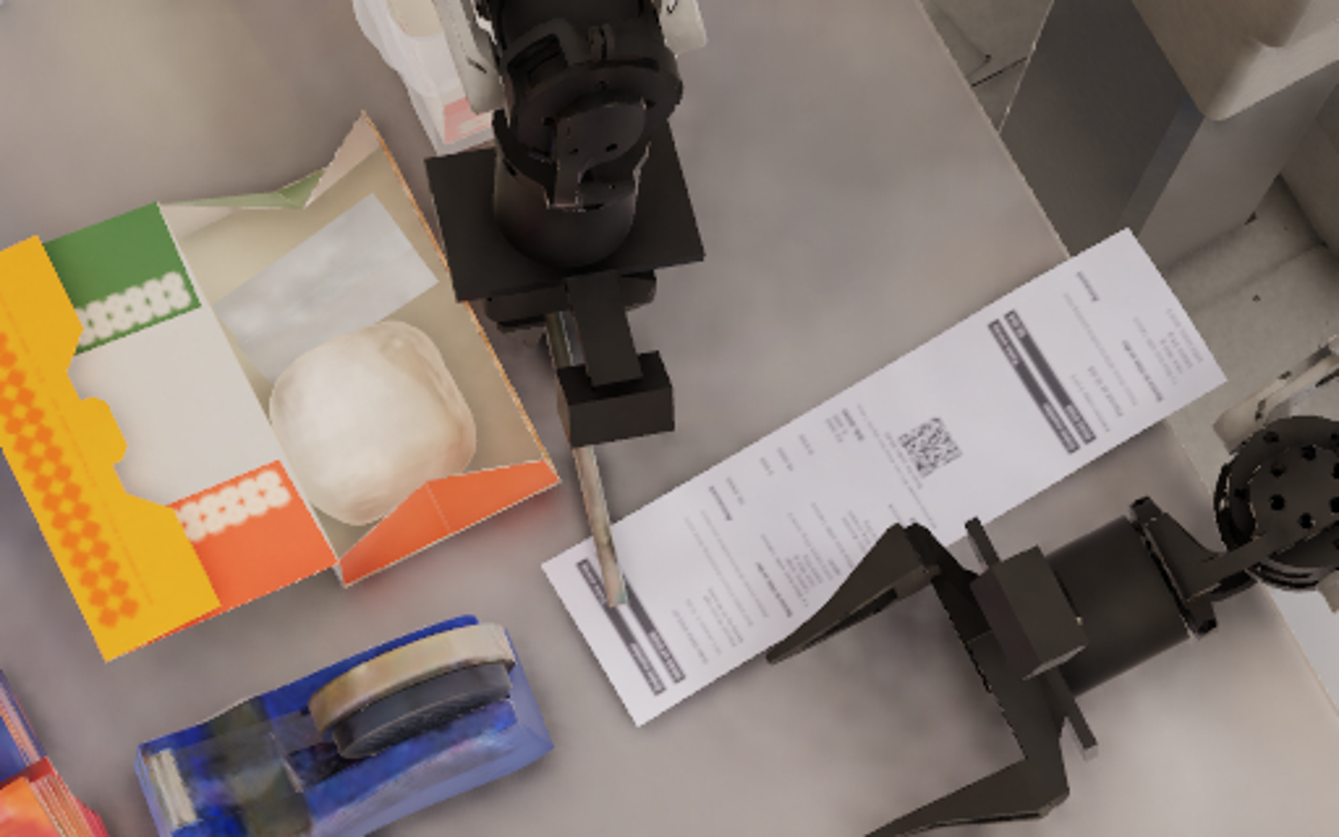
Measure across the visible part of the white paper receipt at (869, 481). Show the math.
Actual size ≈ 29.8 cm
Edge pixels: (589, 645), (1179, 301)
Apparent size = √((1179 - 589)² + (645 - 301)²) = 683 px
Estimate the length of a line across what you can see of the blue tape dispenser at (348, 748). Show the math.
Actual size ≈ 16.5 cm
Edge pixels: (157, 824), (528, 677)
Apparent size = √((528 - 157)² + (824 - 677)²) = 399 px
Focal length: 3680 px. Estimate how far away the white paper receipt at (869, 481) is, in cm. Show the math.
Depth = focal length · actual size / apparent size = 3680 · 29.8 / 683 = 160.6 cm
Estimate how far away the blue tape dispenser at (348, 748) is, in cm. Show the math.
Depth = focal length · actual size / apparent size = 3680 · 16.5 / 399 = 152.2 cm
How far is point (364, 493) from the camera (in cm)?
152.9
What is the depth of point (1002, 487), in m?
1.577
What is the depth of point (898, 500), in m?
1.573
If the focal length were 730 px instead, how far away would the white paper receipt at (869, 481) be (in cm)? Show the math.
Depth = focal length · actual size / apparent size = 730 · 29.8 / 683 = 31.9 cm
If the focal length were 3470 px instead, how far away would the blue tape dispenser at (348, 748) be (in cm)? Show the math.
Depth = focal length · actual size / apparent size = 3470 · 16.5 / 399 = 143.5 cm
